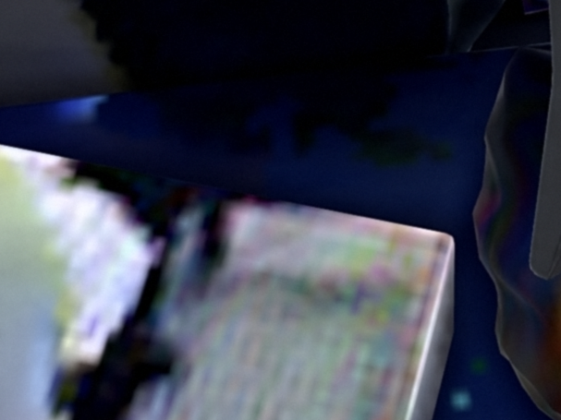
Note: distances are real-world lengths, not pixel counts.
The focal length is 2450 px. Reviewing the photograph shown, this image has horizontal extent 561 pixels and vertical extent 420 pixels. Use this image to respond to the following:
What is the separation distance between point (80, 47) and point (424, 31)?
3.28 inches

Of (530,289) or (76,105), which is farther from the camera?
(76,105)

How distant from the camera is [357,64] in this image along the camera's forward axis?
0.605 m

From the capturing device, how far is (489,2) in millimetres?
618

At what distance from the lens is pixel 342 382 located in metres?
0.498

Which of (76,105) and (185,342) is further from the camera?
(76,105)

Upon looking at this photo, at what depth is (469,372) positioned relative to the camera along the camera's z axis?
549 millimetres

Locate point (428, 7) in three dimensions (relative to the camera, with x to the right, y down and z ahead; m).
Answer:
(0.035, -0.049, 0.585)

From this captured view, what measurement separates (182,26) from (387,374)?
4.81 inches

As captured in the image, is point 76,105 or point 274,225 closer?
point 274,225

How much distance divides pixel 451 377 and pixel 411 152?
0.059 metres

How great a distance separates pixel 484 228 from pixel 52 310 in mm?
101

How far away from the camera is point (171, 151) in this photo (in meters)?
0.581

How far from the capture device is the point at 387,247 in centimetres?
51.2

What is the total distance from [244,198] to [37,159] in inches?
1.81

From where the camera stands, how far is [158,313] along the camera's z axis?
0.508 m

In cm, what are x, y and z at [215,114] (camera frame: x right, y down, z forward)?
(-1.5, -2.3, 58.5)

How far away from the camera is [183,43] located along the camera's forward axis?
589 mm

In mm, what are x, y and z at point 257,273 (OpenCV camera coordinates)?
(-5, 13, 511)

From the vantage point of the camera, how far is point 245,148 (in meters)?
0.580

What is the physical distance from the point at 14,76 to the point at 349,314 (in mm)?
130
